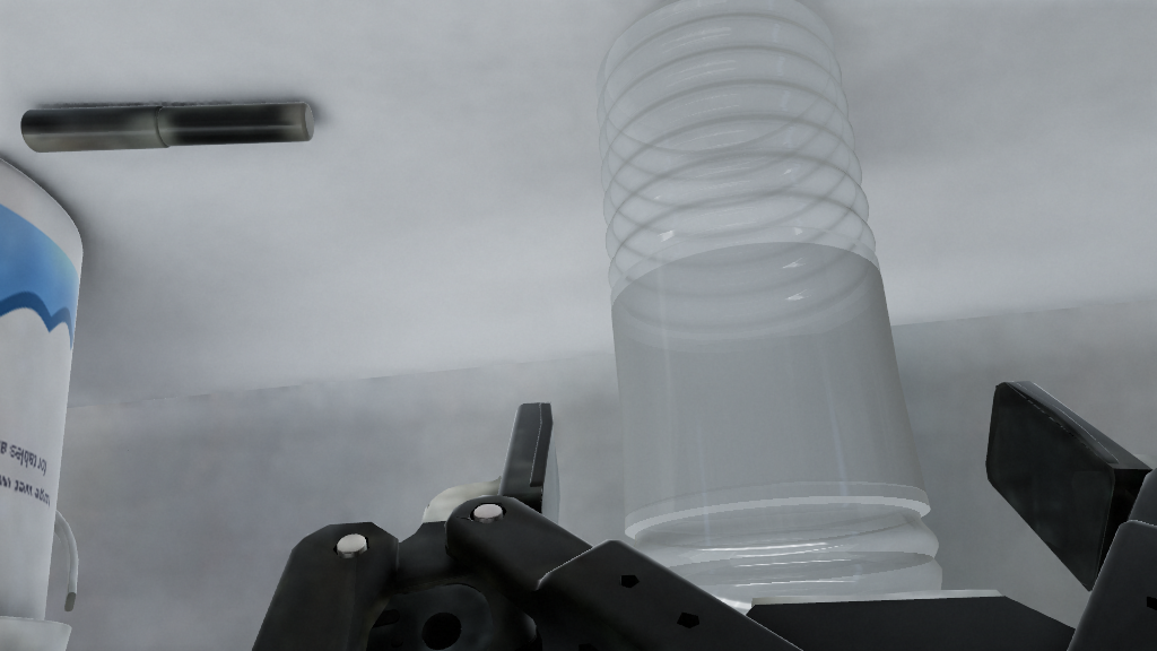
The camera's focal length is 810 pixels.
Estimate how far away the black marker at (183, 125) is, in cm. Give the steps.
Real span ≈ 8.2 cm
Endpoints: (21, 131), (314, 121)
Apparent span = sqrt((314 - 21)^2 + (131 - 121)^2) = 293 px
Distance from the camera = focal length * real span / apparent span = 810 * 8.2 / 293 = 22.7 cm
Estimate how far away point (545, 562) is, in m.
0.103
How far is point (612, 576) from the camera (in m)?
0.092
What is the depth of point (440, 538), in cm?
11.9
